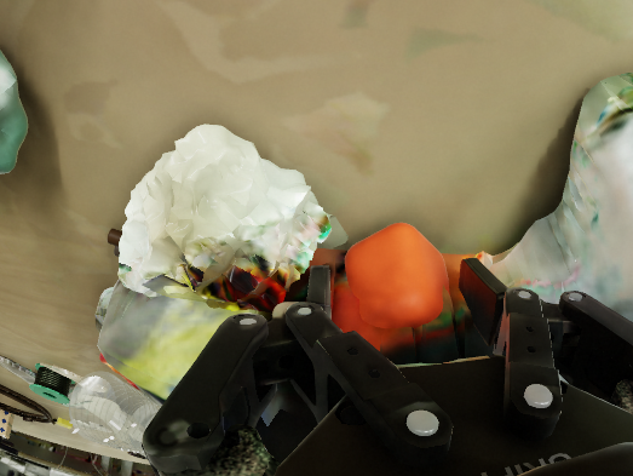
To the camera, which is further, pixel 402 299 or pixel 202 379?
pixel 402 299

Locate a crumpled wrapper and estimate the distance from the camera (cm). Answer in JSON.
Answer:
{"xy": [229, 245], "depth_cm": 13.5}

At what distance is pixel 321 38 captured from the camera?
4.39 inches

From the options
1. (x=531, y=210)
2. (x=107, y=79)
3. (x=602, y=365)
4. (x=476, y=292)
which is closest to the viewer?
(x=602, y=365)

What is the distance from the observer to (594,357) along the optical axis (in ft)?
0.32

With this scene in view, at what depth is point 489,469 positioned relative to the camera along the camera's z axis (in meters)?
0.06

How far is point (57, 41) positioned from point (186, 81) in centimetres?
5.2

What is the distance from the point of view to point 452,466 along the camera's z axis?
6.3cm

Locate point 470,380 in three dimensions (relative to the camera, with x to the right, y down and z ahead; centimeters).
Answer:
(3.7, 3.5, 8.6)

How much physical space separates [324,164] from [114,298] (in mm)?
110

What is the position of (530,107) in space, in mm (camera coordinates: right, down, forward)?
(80, -48, 127)

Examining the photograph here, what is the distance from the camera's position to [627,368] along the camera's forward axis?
8.3 centimetres

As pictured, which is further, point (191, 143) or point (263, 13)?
point (191, 143)

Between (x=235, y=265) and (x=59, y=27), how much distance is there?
108 mm

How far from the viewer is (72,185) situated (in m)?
0.15

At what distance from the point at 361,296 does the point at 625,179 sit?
0.11 m

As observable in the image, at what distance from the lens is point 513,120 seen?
13.2 cm

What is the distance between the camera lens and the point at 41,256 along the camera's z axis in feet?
0.64

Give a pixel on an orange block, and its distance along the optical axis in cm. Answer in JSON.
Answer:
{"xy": [383, 285], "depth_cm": 15.2}
